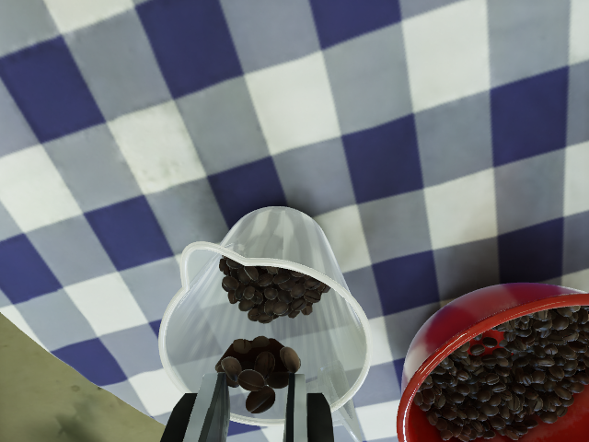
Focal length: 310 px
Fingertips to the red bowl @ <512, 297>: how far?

around 0.142 meters

